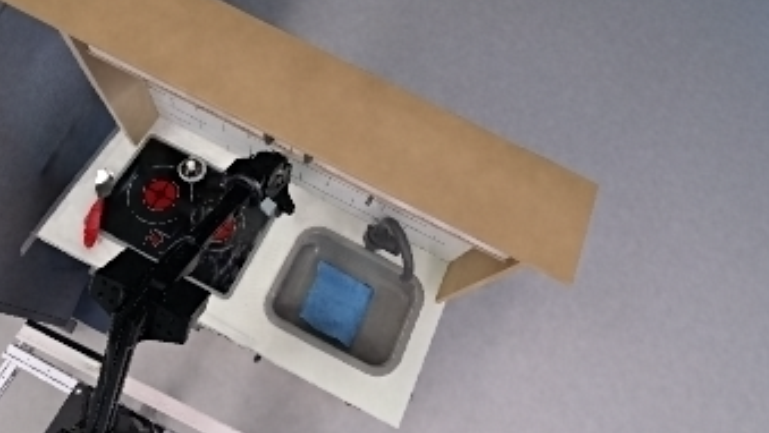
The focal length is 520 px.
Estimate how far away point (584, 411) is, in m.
1.356
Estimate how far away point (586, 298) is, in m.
1.482
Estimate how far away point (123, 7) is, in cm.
54.0
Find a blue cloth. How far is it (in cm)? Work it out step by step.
Location: (332, 302)
Endpoints: (320, 330), (348, 274)
Span in pixels = sqrt((348 - 320)**2 + (330 - 274)**2) = 63 px
Physical span ~ 11.0 cm
Depth = focal length * physical span / span in pixels = 520 * 11.0 / 63 = 90.8 cm
